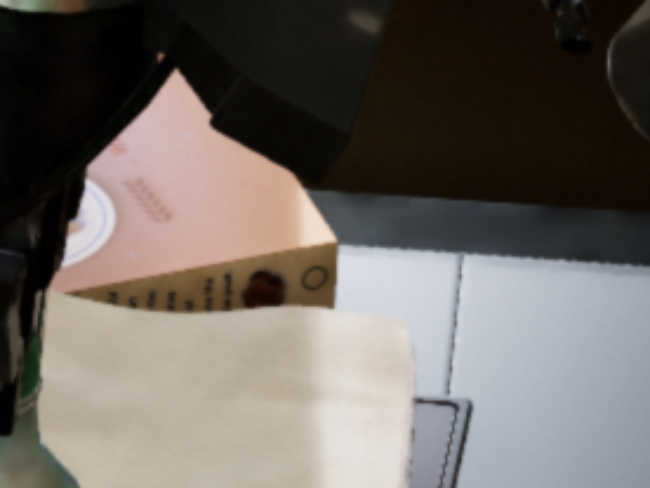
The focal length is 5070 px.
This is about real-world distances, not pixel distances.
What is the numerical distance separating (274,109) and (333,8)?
0.156 feet

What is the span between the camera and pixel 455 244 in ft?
9.109

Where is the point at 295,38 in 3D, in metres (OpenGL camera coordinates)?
(-0.008, 0.056, -1.400)

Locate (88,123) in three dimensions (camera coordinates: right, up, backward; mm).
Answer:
(-67, 34, -1439)

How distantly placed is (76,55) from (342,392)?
57.6 cm

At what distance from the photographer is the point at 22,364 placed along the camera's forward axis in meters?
1.519

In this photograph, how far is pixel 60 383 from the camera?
6.499 ft

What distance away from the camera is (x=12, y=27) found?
55.47 inches

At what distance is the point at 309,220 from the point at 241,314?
0.152 metres

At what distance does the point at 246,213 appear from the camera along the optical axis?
217.7 cm

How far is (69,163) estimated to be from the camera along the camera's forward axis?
1409 mm

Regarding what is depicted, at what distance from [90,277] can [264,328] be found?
13.9cm

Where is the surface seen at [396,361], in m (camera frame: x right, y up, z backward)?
(0.028, -0.046, -2.002)

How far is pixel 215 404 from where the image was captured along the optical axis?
1.977 meters

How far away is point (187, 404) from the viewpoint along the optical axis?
1978 millimetres

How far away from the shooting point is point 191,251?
2153mm

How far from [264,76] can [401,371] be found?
0.624 m
